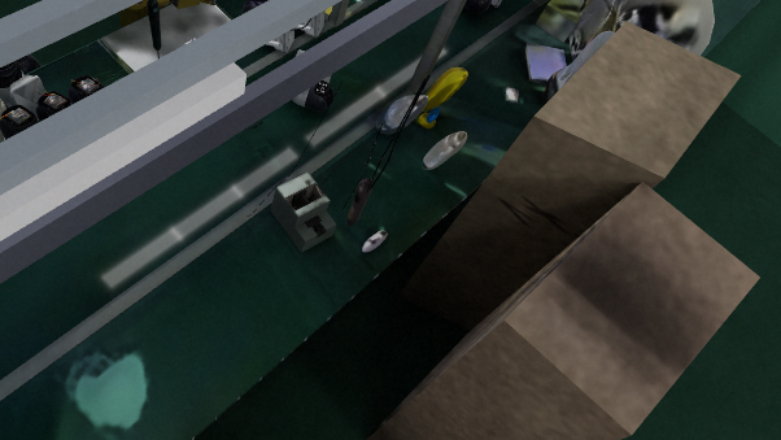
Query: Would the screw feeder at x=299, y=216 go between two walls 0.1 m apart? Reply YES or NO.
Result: NO
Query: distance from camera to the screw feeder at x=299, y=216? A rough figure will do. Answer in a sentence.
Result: From the lens, the screw feeder at x=299, y=216 is about 2.0 m away.
